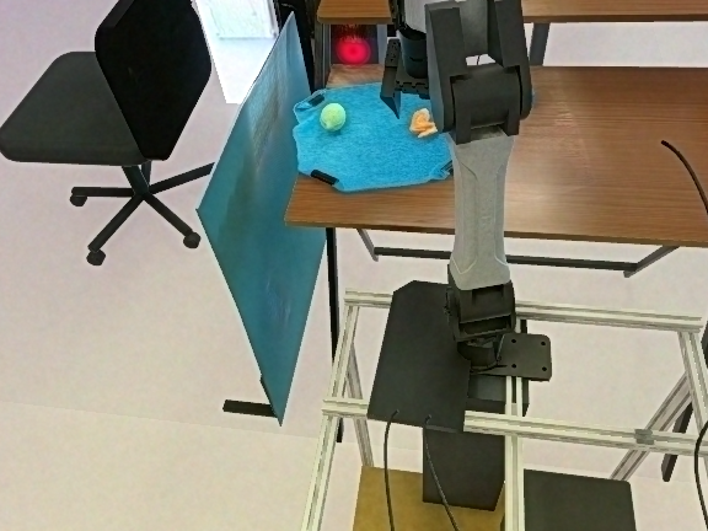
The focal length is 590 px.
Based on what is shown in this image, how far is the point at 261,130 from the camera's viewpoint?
44.53 inches

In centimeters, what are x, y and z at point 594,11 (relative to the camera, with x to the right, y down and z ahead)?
(40.5, -42.8, 100.4)

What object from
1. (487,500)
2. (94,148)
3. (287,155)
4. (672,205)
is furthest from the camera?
(94,148)

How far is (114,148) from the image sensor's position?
1.516 m

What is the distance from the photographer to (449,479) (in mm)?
1062

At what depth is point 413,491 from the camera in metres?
1.197

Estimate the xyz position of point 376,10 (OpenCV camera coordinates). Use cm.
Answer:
(4.1, -45.9, 106.9)

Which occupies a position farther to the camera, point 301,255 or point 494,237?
point 301,255

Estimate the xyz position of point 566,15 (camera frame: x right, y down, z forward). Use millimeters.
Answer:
(357, -422, 1005)

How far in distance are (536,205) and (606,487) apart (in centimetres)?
43.1

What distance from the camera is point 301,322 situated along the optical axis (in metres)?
1.618

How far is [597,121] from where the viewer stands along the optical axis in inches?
40.15

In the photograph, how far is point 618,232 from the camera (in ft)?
2.835

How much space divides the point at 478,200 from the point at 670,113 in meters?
0.572

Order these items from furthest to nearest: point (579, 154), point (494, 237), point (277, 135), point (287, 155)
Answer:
point (287, 155)
point (277, 135)
point (579, 154)
point (494, 237)

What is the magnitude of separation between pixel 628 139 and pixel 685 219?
185 millimetres

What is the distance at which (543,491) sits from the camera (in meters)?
0.887

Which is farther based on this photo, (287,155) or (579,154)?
(287,155)

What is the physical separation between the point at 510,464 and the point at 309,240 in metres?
0.986

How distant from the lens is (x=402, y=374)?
80.1cm

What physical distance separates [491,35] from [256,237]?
658 mm

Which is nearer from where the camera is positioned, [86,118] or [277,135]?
[277,135]

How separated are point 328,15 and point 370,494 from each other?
0.926m
